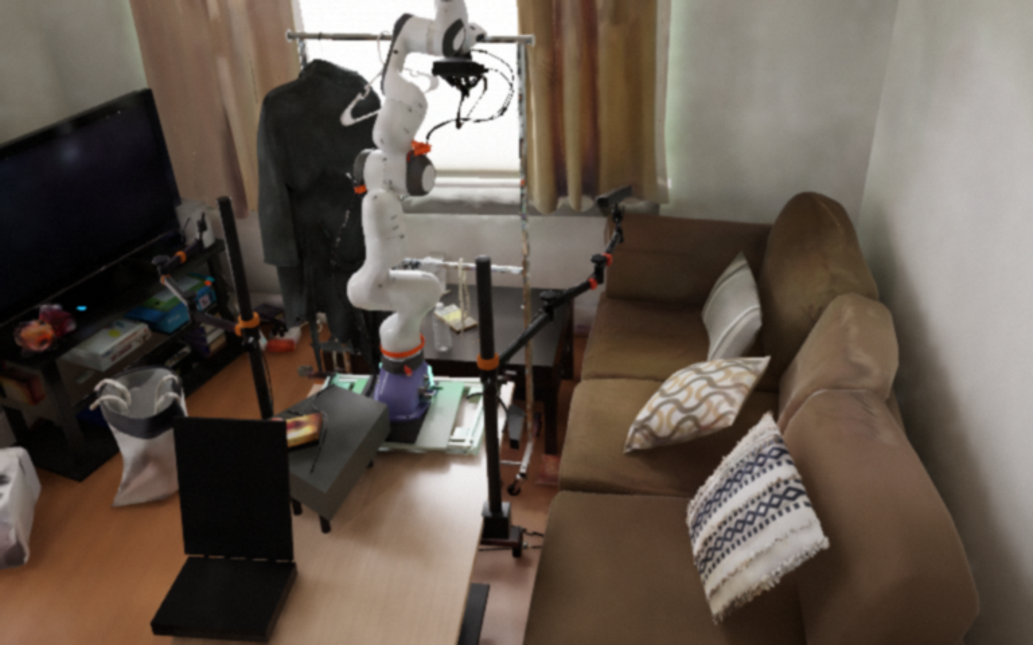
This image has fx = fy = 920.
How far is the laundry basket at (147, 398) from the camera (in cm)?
345.7
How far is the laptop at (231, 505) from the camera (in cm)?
197.3
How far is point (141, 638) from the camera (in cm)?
290.9
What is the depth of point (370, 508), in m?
2.323
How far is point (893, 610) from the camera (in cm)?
188.9
